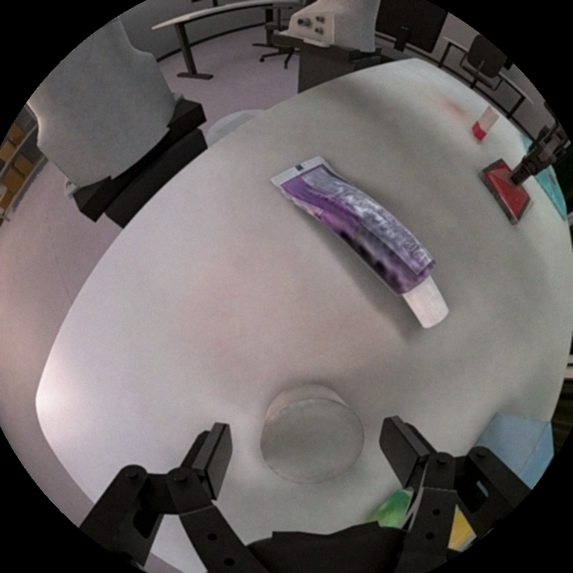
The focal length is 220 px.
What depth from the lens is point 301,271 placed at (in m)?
0.150

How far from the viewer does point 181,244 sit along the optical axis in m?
0.154

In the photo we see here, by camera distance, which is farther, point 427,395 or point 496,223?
point 496,223

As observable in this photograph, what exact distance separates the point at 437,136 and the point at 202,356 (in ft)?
1.190

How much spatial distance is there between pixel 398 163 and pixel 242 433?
271 mm

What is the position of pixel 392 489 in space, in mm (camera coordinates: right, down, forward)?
(86, 164, 108)

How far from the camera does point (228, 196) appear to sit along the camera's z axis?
164 millimetres

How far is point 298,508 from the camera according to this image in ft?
0.349

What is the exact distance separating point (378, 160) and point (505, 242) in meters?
0.180

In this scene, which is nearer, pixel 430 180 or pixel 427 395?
pixel 427 395

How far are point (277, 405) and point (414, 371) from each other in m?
0.102

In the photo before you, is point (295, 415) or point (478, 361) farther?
point (478, 361)

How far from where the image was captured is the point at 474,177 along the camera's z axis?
0.594 ft

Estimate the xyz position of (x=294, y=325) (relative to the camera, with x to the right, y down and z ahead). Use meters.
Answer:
(0.005, 0.025, 0.141)

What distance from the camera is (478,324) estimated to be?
5.51 inches

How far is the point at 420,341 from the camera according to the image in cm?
13.8

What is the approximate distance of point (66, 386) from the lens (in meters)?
0.122
